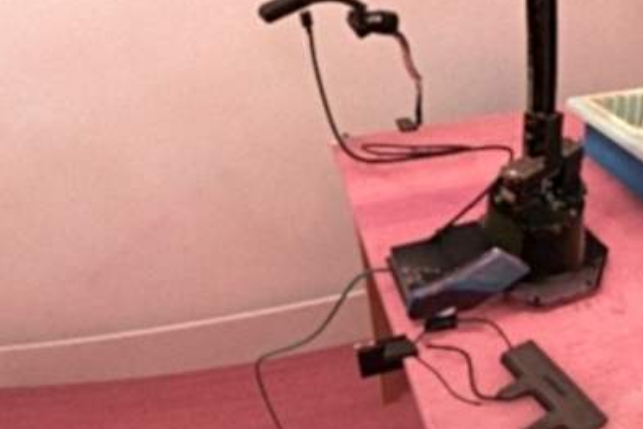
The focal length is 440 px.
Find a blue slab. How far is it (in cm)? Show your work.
Pixel: (444, 290)
Endpoints: (411, 319), (518, 256)
Apparent size = sqrt((518 - 411)^2 + (319 - 256)^2) = 124 px
Real size: about 10.7 cm
Depth = focal length * real size / apparent size = 440 * 10.7 / 124 = 38.0 cm
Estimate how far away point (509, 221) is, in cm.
39.1
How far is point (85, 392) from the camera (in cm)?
119.5
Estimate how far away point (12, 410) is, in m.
1.11
